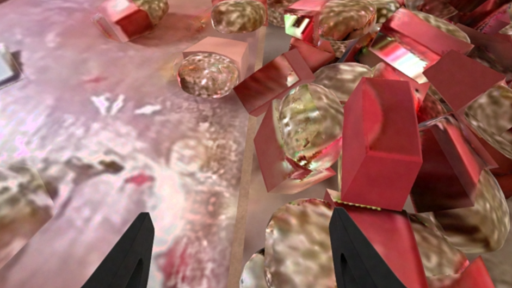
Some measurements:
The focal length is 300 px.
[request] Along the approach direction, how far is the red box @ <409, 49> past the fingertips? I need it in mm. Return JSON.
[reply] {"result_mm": 170}
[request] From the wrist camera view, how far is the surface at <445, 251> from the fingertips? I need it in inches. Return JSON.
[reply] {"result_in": 7}
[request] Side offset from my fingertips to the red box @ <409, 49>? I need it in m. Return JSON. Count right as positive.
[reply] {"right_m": 0.14}
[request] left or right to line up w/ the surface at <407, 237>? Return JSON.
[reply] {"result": "right"}
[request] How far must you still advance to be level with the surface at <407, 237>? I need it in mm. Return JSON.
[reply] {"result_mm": 28}
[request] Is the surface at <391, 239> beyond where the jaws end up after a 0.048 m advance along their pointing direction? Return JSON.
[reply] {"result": false}
